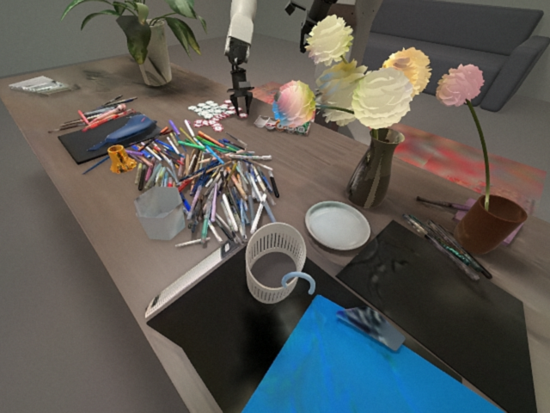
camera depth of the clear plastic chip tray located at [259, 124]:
1.00 meters
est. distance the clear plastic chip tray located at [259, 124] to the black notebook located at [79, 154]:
0.63 meters
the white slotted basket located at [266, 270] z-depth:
0.55 meters
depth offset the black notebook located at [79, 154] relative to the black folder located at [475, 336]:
0.32 meters
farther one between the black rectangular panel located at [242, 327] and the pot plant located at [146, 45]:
The pot plant
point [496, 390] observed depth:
0.43 meters
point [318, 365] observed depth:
0.42 meters
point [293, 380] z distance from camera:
0.40 meters
